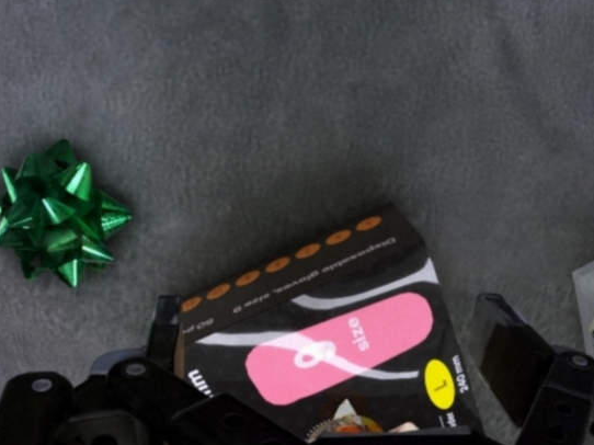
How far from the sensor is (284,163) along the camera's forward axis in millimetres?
275

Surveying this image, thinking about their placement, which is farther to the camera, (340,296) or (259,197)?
(259,197)

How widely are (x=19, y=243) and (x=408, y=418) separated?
0.202 meters

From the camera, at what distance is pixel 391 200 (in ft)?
0.933

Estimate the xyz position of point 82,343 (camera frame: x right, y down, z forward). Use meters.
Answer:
(-0.118, 0.066, 0.291)

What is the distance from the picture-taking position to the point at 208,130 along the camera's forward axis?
0.866ft

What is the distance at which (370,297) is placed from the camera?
0.776ft

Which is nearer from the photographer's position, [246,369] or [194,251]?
[246,369]

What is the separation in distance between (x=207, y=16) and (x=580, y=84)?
19.4cm

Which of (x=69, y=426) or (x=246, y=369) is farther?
(x=246, y=369)

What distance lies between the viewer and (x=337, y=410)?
0.247 meters

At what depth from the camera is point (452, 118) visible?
0.275 m

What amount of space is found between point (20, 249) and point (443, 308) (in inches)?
7.99

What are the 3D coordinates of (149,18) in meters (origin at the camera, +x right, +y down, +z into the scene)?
(-0.065, -0.096, 0.245)

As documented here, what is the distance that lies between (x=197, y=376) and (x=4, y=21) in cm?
19.3

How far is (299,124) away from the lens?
269mm

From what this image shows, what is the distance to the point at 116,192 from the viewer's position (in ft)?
0.877

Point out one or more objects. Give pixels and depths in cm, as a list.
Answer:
- green bow [50, 223]: 23.8 cm
